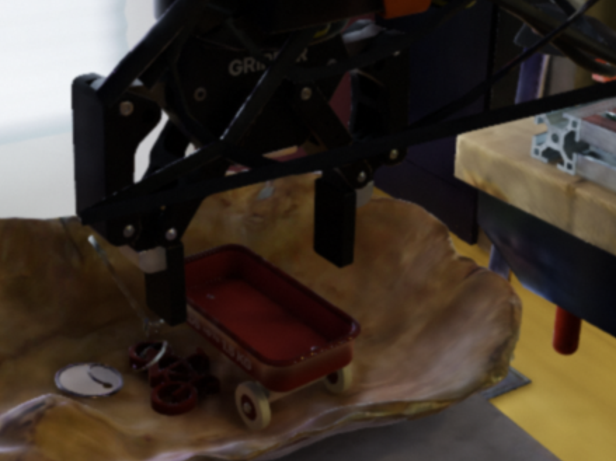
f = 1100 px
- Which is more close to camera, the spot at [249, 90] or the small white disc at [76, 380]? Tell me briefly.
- Should be the spot at [249, 90].
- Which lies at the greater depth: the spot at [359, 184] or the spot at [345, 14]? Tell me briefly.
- The spot at [359, 184] is farther.
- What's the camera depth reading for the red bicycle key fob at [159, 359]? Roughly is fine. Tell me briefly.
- About 0.51 m.
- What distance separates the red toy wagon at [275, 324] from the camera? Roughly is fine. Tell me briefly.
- About 0.49 m from the camera.
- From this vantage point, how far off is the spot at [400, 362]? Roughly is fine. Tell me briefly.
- It's roughly 0.50 m from the lens.
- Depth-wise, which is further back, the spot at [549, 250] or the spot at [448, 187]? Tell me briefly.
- That would be the spot at [448, 187].
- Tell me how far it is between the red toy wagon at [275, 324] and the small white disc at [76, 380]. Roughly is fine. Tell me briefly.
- About 0.09 m.
